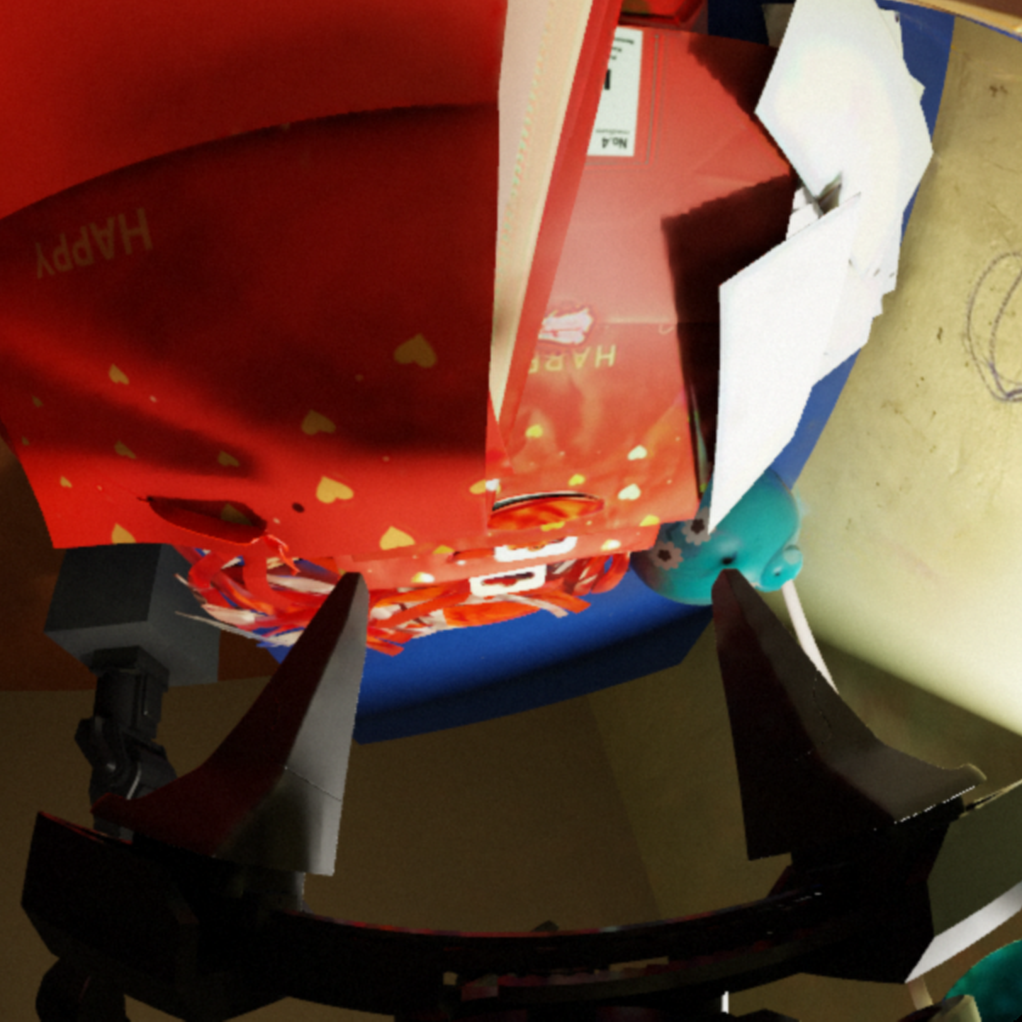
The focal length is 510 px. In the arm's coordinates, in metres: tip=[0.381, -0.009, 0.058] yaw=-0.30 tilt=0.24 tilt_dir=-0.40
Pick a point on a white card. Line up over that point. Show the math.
White card: at (773, 320)
Where the gripper would land: (491, 426)
Error right in the image ≈ 0.118 m
Error up in the image ≈ 0.019 m
Image right, in the arm's axes = (cos(yaw), sin(yaw)) = (cos(-0.30), sin(-0.30)) = (0.955, -0.296)
Image up, in the arm's axes = (-sin(yaw), cos(yaw)) = (0.296, 0.955)
Move = error right * image right + error up * image up = 0.118 * (0.955, -0.296) + 0.019 * (0.296, 0.955) = (0.118, -0.017) m
New position = tip + move = (0.381, -0.009) + (0.118, -0.017) = (0.499, -0.026) m
Length of the move = sqrt(0.118^2 + (-0.017)^2) = 0.119 m
Lined up before the move (within 0.02 m)? 0.119 >= 0.02, so no
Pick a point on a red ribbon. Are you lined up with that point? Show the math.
Red ribbon: at (263, 593)
Where the gripper would land: (491, 426)
Error right in the image ≈ -0.143 m
Error up in the image ≈ -0.174 m
Image right, in the arm's axes = (cos(yaw), sin(yaw)) = (cos(-0.30), sin(-0.30)) = (0.955, -0.296)
Image up, in the arm's axes = (-sin(yaw), cos(yaw)) = (0.296, 0.955)
Move = error right * image right + error up * image up = -0.143 * (0.955, -0.296) + (-0.174) * (0.296, 0.955) = (-0.188, -0.124) m
New position = tip + move = (0.381, -0.009) + (-0.188, -0.124) = (0.193, -0.133) m
Length of the move = sqrt((-0.188)^2 + (-0.124)^2) = 0.225 m
Lined up (within 0.02 m)? 0.225 >= 0.02, so no
